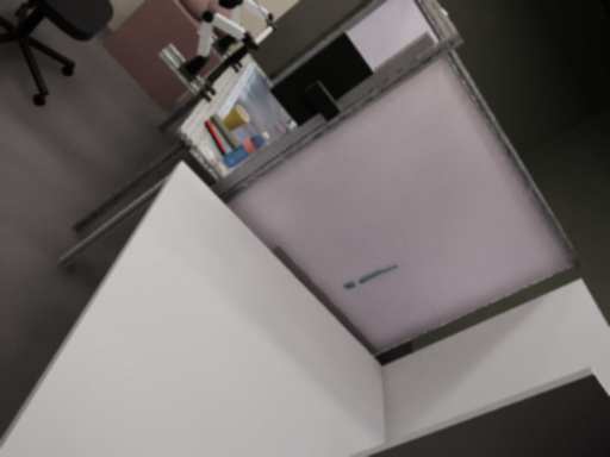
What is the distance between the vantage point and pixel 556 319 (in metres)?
1.97

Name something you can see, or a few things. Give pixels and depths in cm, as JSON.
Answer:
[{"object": "water bottle", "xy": [238, 152], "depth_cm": 206.2}, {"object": "yellow cup", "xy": [234, 120], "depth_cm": 222.6}]

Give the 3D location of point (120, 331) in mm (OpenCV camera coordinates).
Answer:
(-454, 254, 1273)

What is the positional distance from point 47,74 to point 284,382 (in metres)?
2.07

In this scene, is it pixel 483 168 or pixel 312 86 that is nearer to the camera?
pixel 312 86

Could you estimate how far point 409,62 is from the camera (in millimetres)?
1722

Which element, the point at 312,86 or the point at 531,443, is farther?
the point at 312,86

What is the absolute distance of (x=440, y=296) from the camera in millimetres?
2264

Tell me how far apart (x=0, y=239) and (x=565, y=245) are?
2.21 m

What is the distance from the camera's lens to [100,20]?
2.43 m

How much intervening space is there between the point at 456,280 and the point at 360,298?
0.42 m

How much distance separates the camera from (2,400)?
5.597 ft

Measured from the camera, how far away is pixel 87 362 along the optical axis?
1.15 meters

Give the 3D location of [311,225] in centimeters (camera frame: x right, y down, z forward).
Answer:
(2.7, -1.2, 211.6)

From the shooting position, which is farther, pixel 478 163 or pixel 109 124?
pixel 109 124

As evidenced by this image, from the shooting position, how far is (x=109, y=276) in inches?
52.32

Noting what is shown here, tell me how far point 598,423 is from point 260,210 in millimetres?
1601

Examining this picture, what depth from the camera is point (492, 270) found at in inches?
85.11
